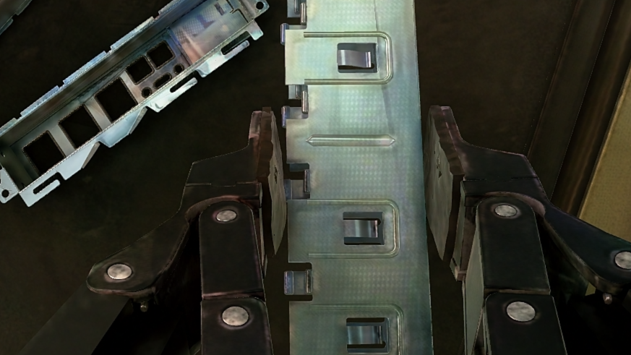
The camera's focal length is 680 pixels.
Q1. Quick check: how far is the spot at 582,152 from the spot at 243,215?
[a] 46 cm
[b] 5 cm
[c] 11 cm
[d] 23 cm
A1. d

Q2. what is distance of the spot at 99,24 to the camera
[a] 58 cm
[b] 31 cm
[c] 109 cm
A2. b

Q3. From where this photo was taken, how far away is the spot at 374,82?
[a] 16 cm
[b] 71 cm
[c] 33 cm
A3. a

Q4. Tell me the distance from the viewpoint to the spot at 582,152.
[a] 14 cm
[b] 140 cm
[c] 65 cm
[d] 30 cm
A4. d

